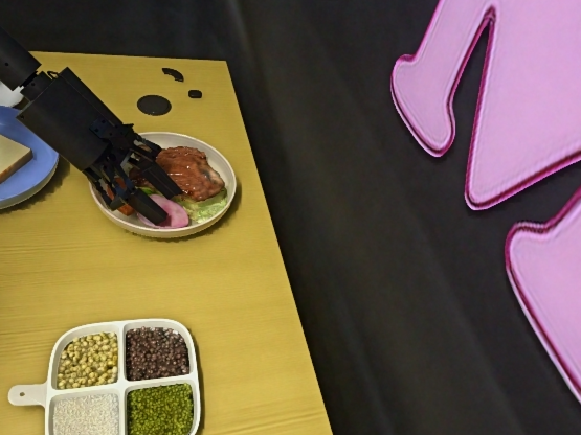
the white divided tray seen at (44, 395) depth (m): 0.565
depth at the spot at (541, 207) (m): 0.351
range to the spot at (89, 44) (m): 1.417
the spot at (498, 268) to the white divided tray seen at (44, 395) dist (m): 0.475
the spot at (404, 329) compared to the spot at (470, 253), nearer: spot at (470, 253)
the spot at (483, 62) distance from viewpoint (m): 0.394
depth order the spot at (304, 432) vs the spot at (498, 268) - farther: spot at (304, 432)
